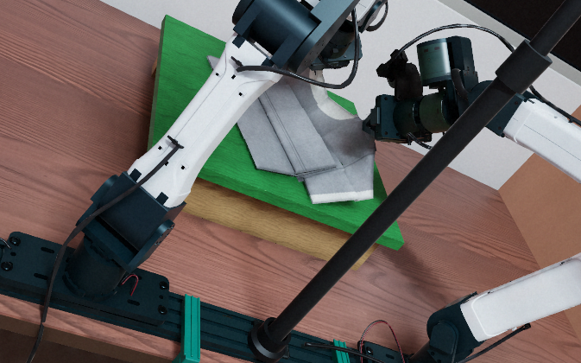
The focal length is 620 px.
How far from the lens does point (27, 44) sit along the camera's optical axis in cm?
106.4

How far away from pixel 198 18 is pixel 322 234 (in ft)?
2.008

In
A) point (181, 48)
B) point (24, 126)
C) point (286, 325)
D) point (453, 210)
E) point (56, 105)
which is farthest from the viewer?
point (453, 210)

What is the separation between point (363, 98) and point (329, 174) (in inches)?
22.39

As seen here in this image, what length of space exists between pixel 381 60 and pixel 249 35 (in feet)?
2.826

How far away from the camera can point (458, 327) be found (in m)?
0.863

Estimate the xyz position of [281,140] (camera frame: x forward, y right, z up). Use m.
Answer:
(1.037, -0.015, 0.069)

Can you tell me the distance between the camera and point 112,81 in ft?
3.681

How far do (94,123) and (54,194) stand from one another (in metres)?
0.194

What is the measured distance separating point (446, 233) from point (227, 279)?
65.3cm

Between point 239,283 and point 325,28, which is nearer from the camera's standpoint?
point 325,28

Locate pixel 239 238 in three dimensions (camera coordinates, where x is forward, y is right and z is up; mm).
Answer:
(996, -81, -89)

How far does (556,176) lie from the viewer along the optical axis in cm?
158.6

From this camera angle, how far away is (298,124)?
1.073m

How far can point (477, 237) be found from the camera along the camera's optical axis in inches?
57.80

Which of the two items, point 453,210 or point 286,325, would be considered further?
point 453,210

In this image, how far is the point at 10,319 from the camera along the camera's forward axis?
0.696 m

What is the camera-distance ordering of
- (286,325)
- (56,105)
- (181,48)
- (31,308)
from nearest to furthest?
(31,308)
(286,325)
(56,105)
(181,48)

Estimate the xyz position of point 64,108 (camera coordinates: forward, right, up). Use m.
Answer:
(0.994, -0.363, 0.117)

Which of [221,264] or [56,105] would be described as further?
[56,105]

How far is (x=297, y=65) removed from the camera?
640mm

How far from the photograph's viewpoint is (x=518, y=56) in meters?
0.575

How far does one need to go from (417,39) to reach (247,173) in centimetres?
32.3
